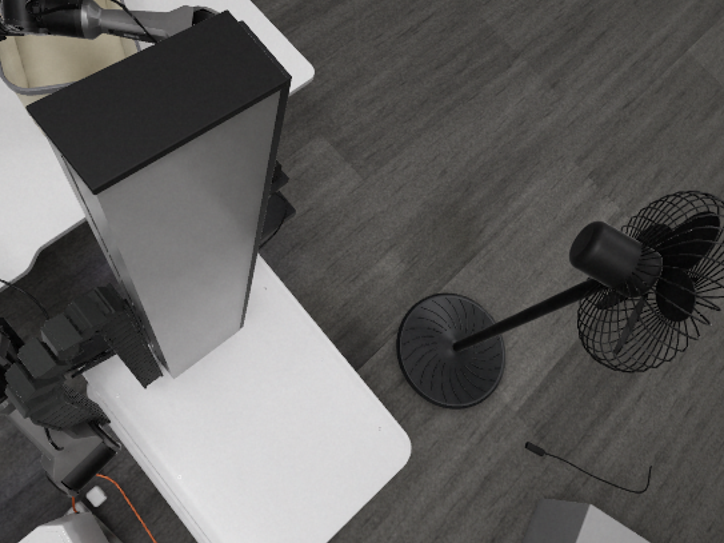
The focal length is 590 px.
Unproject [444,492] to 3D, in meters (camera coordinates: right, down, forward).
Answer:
(0.277, 0.740, 1.969)

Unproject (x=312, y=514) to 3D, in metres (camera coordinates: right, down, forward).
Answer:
(-0.108, 0.533, 1.293)

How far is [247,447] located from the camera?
130.6 centimetres

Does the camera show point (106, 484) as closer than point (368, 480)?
No

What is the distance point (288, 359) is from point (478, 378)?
92.2 centimetres

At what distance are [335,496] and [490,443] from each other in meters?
0.903

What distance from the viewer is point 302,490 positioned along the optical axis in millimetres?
1304

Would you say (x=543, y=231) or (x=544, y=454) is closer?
(x=544, y=454)

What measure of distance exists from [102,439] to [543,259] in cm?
184.5

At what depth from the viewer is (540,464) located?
2.076 meters

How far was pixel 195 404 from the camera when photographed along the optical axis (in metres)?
1.309

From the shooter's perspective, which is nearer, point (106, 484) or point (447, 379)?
point (106, 484)

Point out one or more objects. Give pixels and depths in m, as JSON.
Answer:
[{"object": "fan", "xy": [451, 375], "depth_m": 2.054}]

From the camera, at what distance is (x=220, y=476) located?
1274 millimetres

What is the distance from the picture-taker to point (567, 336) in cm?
225.2

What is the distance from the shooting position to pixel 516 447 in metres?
2.074

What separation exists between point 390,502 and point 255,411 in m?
0.801

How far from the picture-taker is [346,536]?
1856 millimetres
